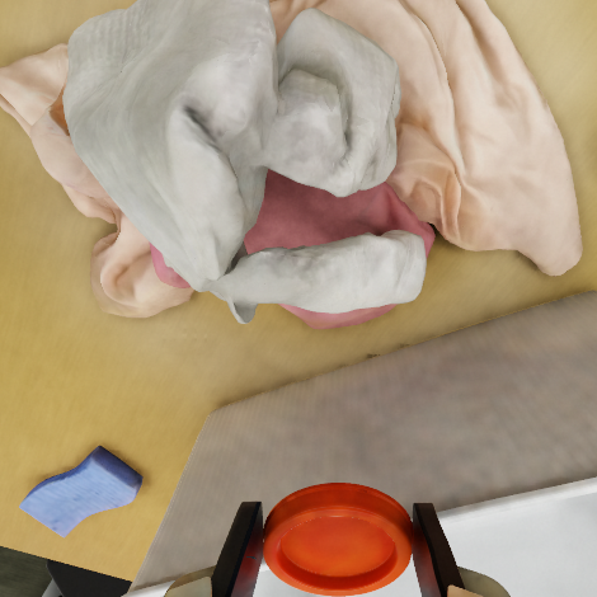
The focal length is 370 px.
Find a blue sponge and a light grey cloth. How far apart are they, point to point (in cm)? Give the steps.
Blue sponge: pixel (113, 490), depth ~ 37.5 cm
Light grey cloth: pixel (146, 87), depth ~ 11.1 cm
Offset across the image ~ 31.3 cm
Depth offset = 37.5 - 11.1 = 26.4 cm
Total distance = sqrt(offset across the image**2 + depth offset**2) = sqrt(31.3**2 + 26.4**2) = 40.9 cm
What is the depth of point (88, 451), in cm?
37.4
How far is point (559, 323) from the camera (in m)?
0.277
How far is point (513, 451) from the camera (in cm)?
19.9
